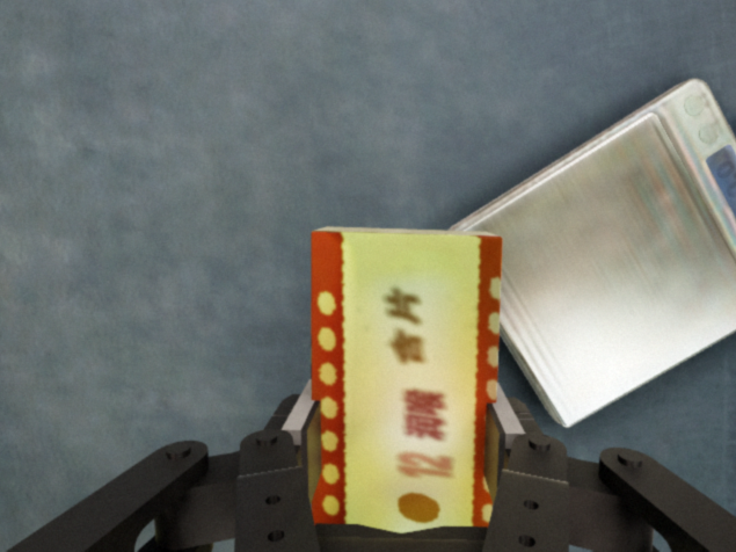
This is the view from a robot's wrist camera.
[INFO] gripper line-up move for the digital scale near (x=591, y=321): 7.9 centimetres to the right, 1.8 centimetres up
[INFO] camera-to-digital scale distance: 19.3 centimetres
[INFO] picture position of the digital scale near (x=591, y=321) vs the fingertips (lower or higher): higher
